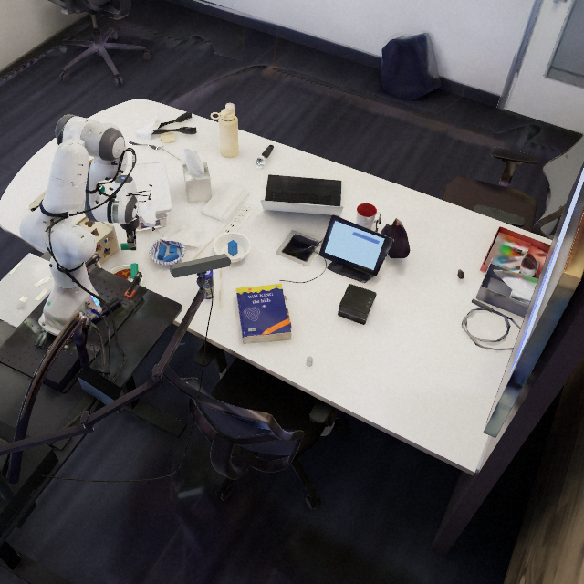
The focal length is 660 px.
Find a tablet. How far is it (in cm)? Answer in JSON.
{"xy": [350, 242], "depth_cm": 266.9}
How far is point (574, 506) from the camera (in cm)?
213.0
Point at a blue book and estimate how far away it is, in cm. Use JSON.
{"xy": [262, 312], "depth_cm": 252.9}
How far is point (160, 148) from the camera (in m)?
3.178
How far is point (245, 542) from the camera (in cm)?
276.2
